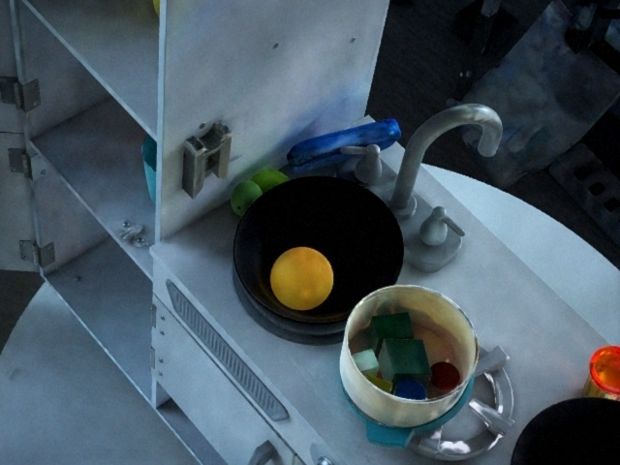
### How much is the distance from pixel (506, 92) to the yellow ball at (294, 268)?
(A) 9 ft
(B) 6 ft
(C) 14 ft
(B) 6 ft

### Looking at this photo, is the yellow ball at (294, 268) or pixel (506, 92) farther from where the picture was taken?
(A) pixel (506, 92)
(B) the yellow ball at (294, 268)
(A) pixel (506, 92)

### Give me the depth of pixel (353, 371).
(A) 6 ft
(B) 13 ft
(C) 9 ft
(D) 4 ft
(D) 4 ft

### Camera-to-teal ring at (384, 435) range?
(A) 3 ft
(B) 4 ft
(B) 4 ft

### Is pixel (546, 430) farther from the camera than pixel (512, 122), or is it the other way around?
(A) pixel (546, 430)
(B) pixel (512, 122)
(B) pixel (512, 122)

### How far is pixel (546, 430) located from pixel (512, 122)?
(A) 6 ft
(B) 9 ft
(A) 6 ft

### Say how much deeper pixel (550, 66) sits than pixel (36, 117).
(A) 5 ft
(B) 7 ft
(A) 5 ft

